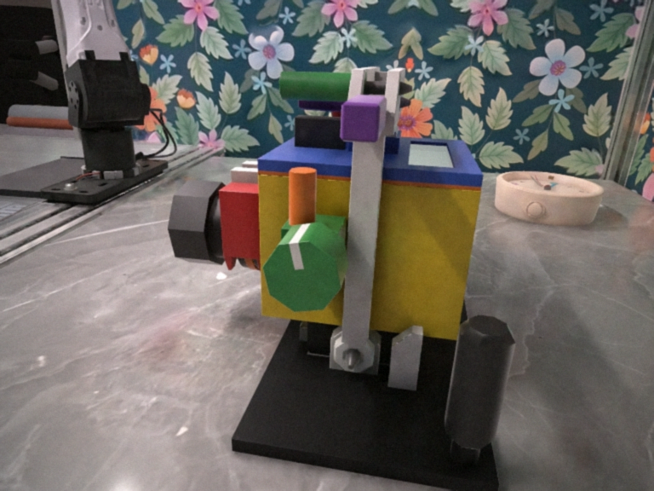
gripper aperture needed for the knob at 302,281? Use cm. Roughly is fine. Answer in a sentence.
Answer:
The knob at 302,281 has a width of 3 cm.
